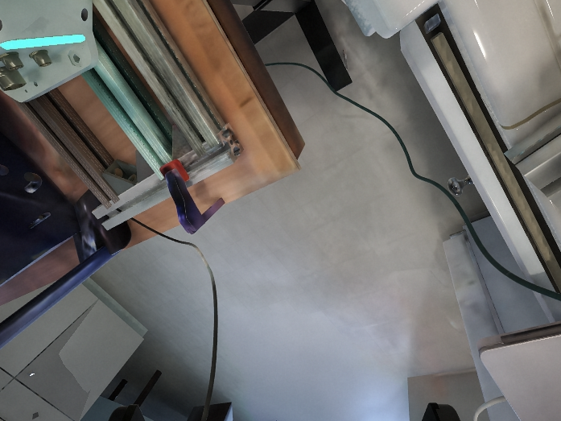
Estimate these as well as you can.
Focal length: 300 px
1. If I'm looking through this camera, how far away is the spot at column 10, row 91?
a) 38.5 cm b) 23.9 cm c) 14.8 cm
a
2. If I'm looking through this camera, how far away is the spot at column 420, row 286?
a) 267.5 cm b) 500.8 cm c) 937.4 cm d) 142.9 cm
d
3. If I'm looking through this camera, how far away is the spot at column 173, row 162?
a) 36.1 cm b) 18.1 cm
a
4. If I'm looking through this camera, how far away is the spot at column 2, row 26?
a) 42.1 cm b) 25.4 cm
b
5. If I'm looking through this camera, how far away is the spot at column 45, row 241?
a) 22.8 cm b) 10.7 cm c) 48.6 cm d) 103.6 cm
c
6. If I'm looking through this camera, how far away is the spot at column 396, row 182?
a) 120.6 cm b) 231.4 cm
a
